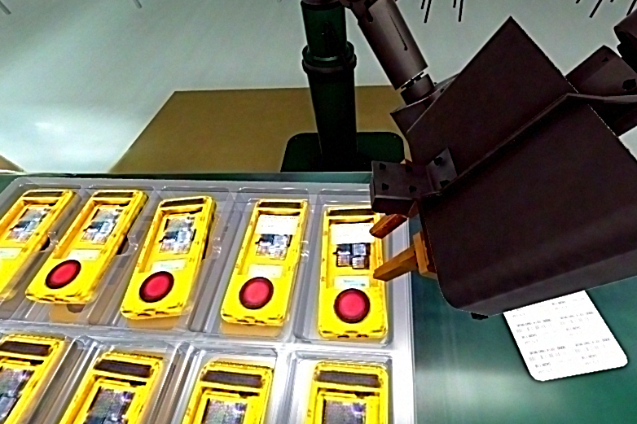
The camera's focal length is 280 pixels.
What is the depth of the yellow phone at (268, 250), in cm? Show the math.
Real size ≈ 13.8 cm
Edges: (250, 323), (281, 199)
Size in pixels = sqrt((281 - 250)^2 + (323 - 199)^2) = 128 px
Distance = focal length * real size / size in pixels = 280 * 13.8 / 128 = 30.2 cm
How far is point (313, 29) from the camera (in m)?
0.642
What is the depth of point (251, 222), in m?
0.306
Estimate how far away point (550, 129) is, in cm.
11.4
